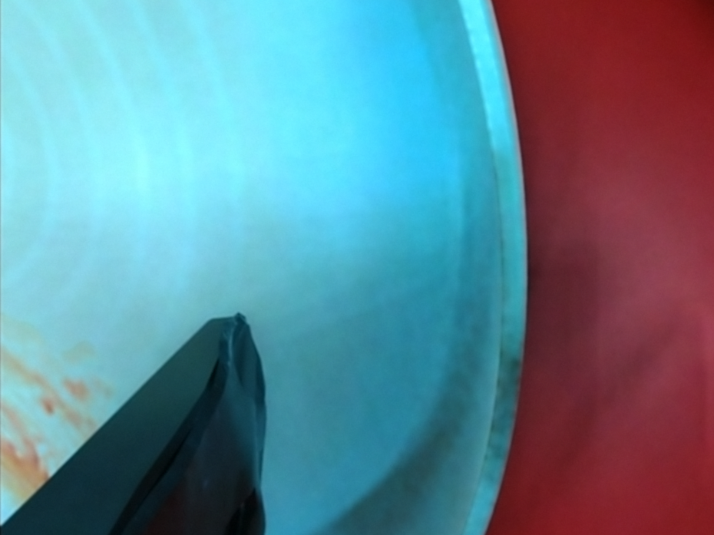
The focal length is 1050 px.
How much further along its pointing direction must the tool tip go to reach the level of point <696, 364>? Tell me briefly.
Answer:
The axial distance from the jaws to point <696, 364> is 0.4 inches.
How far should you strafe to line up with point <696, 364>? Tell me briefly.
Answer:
The left/right gap between the gripper fingers and point <696, 364> measures 0.9 inches to the right.
